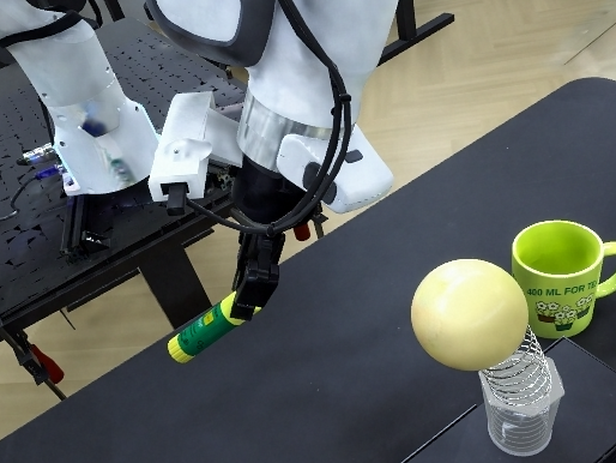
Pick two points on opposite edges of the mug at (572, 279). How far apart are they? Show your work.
Real span ≈ 11.9 cm
Endpoints: (572, 222), (572, 335)
Span in pixels = 335 − 222 = 113 px
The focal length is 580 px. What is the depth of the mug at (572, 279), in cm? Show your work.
Depth = focal length × real span / span in pixels = 580 × 11.9 / 113 = 61.1 cm
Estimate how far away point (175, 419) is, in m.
0.652
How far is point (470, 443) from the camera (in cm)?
47.2
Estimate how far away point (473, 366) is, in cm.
35.8
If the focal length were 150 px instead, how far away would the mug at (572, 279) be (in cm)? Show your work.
Depth = focal length × real span / span in pixels = 150 × 11.9 / 113 = 15.8 cm
